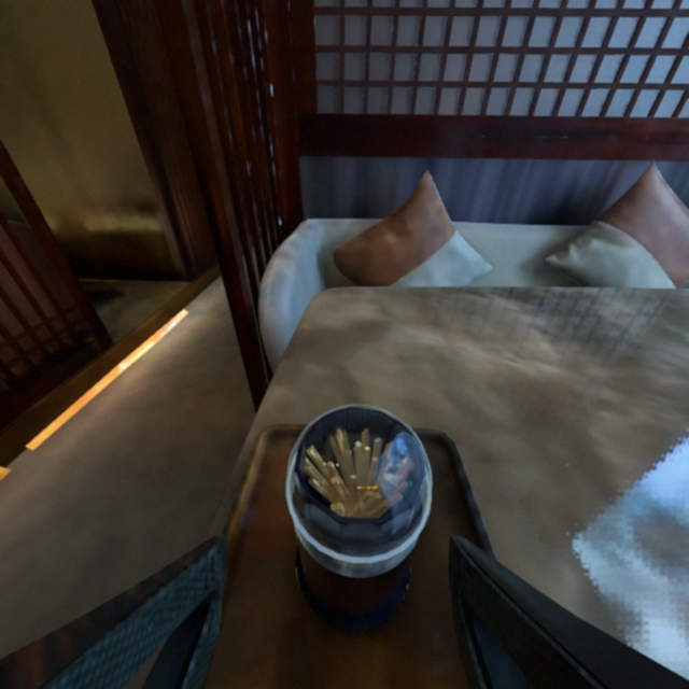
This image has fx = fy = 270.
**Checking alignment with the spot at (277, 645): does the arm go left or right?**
Easy: left.

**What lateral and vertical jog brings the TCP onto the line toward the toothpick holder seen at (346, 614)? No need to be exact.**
0.00 meters to the right and 0.03 meters down, then it's aligned.

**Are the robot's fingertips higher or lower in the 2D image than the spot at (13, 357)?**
In the 2D image, the robot's fingertips appear lower than the spot at (13, 357).

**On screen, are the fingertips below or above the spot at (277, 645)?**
The fingertips appear above the spot at (277, 645) in the shot.

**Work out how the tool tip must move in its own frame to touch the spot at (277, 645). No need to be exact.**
The TCP reaches the spot at (277, 645) after a tool-frame translation of 0.02 meters to the left, 0.05 meters down and 0.02 meters forward.

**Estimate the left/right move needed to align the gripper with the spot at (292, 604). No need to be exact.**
0.02 meters to the left or so.

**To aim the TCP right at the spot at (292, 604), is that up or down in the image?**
Go down to aim at the spot at (292, 604).

